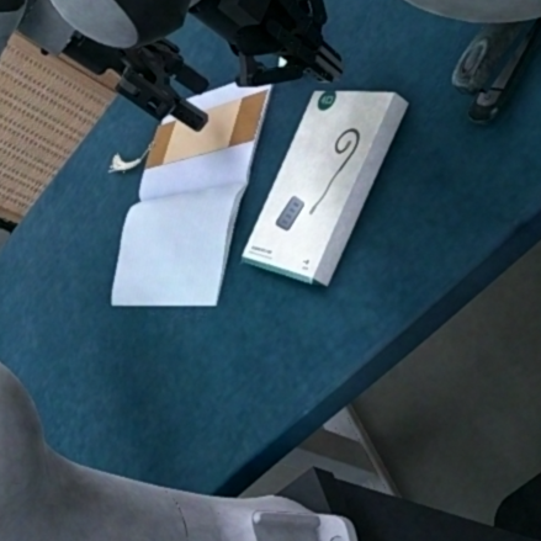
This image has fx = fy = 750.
Can you tell how far the black stapler at (491, 69) is from the camera? The scene depth at the black stapler at (491, 69) is 62.6 centimeters.
Which is closer: the white box at (302, 238), the open white notebook at (210, 189)? Checking the white box at (302, 238) against the open white notebook at (210, 189), the one with less depth is the white box.
What is the direct line distance between the white box at (302, 238) and the spot at pixel (102, 498)? Measured point to point, the white box at (302, 238) and the spot at pixel (102, 498) are 35.0 centimeters apart.
With the spot at pixel (102, 498) as zero, what's the depth of the spot at pixel (280, 282)? From the camera, the spot at pixel (280, 282) is more distant than the spot at pixel (102, 498) by 30.7 centimeters.
What's the distance from my viewpoint to the spot at pixel (146, 475)? The camera sees the spot at pixel (146, 475) at a depth of 78.8 centimeters.
For this image, is the camera closer to the spot at pixel (160, 85) or not, when compared with the spot at pixel (79, 263)? Write 1 for yes and 0 for no. 1
Estimate the camera's range to the spot at pixel (370, 483). The spot at pixel (370, 483) has a depth from the camera of 144.7 centimeters.
What's the range from the camera to the spot at pixel (349, 329)? The estimated depth of the spot at pixel (349, 329) from the camera is 67.2 centimeters.
